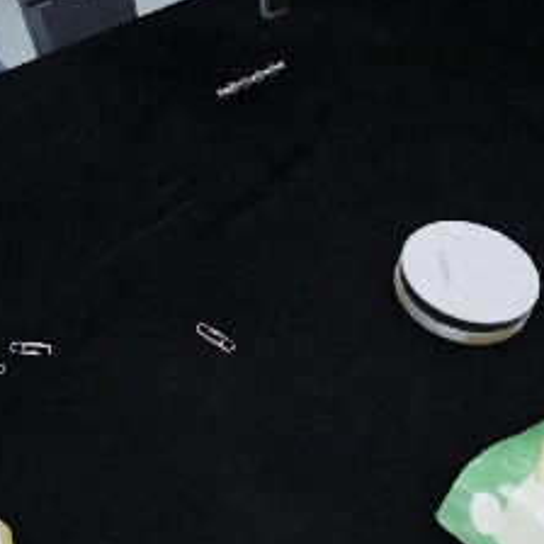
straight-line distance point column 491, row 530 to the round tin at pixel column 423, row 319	11 centimetres
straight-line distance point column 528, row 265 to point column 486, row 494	14 centimetres
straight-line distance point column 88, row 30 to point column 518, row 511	71 centimetres
